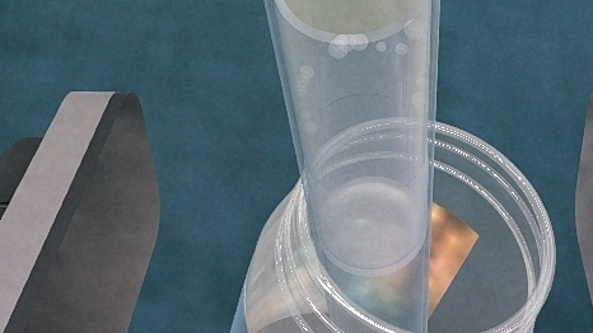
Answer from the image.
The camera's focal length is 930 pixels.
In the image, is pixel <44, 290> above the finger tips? No.
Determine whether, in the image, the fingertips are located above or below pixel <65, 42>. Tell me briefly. The fingertips appear below pixel <65, 42> in the image.
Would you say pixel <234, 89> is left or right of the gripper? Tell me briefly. Left for pixel <234, 89>.
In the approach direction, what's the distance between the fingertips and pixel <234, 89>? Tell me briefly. Close to 182 mm.
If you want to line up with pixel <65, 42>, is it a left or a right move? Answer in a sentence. For pixel <65, 42>, it's left.
